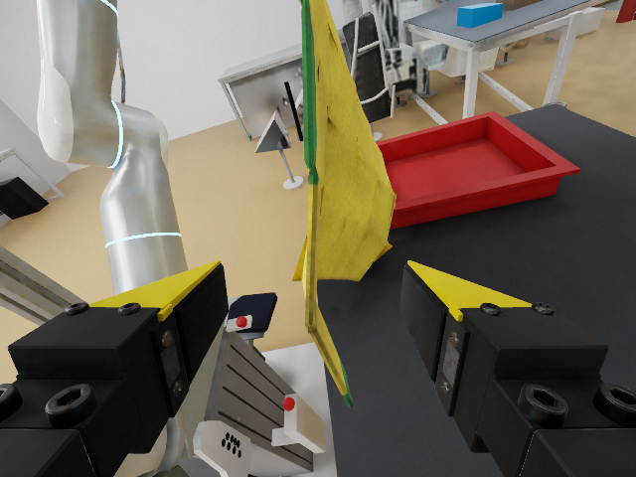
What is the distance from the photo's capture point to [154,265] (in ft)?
1.546

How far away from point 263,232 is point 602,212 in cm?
172.2

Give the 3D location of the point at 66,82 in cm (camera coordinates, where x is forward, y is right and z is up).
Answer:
(42.4, -39.3, 24.3)

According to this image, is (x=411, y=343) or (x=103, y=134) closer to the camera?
(x=411, y=343)

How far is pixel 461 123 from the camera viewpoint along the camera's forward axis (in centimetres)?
65.8

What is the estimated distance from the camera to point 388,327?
15.86 inches

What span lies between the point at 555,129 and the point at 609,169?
18.3cm

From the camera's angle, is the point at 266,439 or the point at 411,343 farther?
the point at 266,439

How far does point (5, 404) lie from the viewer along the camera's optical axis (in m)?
0.040

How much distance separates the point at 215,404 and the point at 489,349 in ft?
1.711

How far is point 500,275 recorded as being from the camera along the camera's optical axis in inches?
16.26

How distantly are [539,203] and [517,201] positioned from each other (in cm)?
3.4

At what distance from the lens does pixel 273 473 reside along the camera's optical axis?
0.780 metres

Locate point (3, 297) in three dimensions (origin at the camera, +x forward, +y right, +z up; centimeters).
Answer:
(34.3, -39.7, -7.5)

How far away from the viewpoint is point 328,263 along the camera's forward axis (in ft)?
0.995

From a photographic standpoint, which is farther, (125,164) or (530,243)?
(125,164)

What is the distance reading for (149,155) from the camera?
515 mm
